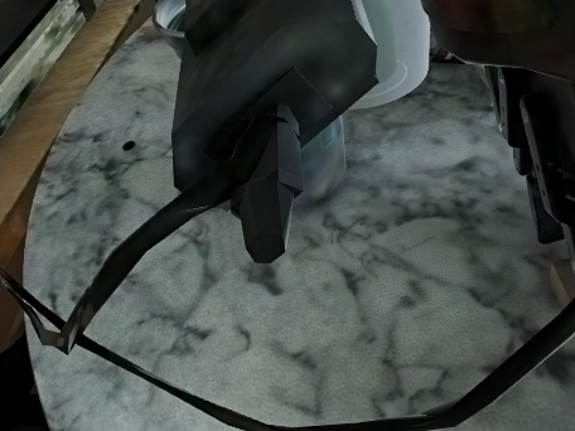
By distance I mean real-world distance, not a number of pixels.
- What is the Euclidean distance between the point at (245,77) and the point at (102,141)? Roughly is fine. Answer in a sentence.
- The distance is about 16 inches.
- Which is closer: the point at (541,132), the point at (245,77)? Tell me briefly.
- Looks like the point at (245,77).
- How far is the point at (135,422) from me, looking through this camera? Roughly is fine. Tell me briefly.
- About 11 inches.
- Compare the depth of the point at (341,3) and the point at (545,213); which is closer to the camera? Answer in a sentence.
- The point at (341,3) is nearer.
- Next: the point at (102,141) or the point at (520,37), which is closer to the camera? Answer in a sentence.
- Pretty sure it's the point at (520,37).
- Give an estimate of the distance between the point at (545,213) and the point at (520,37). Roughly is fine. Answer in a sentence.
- It's about 5 inches.
